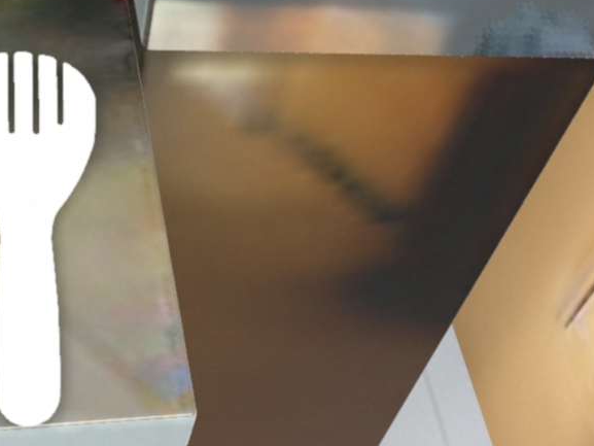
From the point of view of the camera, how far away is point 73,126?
27.97 inches

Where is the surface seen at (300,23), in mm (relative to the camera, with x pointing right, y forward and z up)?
(2, 782, 140)

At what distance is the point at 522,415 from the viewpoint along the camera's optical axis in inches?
58.84

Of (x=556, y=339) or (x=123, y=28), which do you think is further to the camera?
(x=556, y=339)

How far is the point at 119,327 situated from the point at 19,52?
21.6 centimetres

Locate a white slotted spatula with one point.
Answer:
[25,348]

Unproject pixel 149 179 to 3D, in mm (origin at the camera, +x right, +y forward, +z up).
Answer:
(-93, 705, 27)

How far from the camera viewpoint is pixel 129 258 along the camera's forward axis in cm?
66.4

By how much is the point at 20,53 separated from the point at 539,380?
92.6cm

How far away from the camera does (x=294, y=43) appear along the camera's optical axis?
798mm

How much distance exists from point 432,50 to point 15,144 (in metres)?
0.319

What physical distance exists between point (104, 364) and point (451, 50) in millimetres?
376

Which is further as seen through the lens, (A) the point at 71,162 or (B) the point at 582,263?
(B) the point at 582,263

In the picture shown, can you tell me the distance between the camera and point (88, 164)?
70.2 cm

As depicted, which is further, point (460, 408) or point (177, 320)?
point (460, 408)

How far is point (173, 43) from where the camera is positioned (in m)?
0.773

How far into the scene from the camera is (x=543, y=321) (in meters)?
1.436

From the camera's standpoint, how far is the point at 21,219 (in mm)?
656
